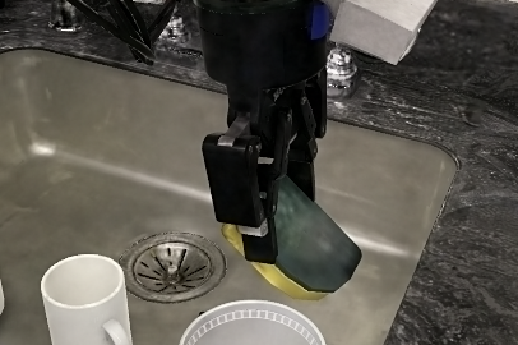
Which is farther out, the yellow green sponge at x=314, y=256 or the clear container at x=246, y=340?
The clear container

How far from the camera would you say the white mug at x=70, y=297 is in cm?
65.5 cm

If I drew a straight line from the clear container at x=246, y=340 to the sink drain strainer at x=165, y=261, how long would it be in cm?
20.4 cm

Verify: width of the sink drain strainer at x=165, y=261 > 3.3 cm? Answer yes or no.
Yes

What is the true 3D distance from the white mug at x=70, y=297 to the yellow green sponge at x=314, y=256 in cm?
26.7 cm

